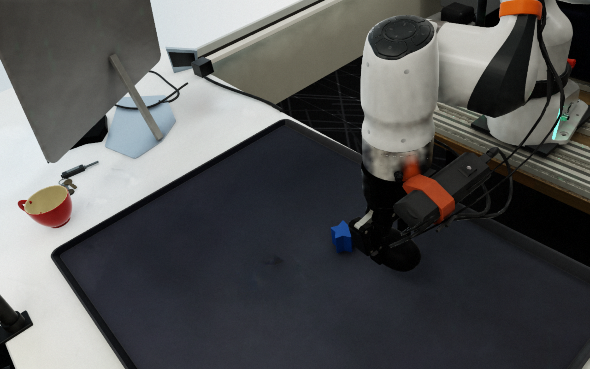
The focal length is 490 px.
I'm wondering how far the blue block located at (338, 233) is from the small gadget located at (74, 169).
A) 0.69 m B) 6.06 m C) 1.43 m D) 2.94 m
A
Of the point at (92, 276) and the small gadget located at (74, 169), which lies nearer to the camera?
A) the point at (92, 276) B) the small gadget located at (74, 169)
A
Taking 0.6 m as the threshold, is the desk cable located at (243, 93) beyond it from the camera?
A) Yes B) No
A
Who's closer to the camera, the red cup located at (56, 212) or the blue block located at (338, 233)?
A) the blue block B) the red cup
A
Between the point at (496, 114) and the desk cable located at (243, 93), what's the distance?
A) 0.58 m B) 0.38 m C) 0.87 m
C
Is it the case that the point at (203, 203) is closer to the camera than the point at (396, 253)?
A) No B) Yes
A
please estimate depth for the point at (496, 114)
A) 1.23 m B) 0.57 m
B
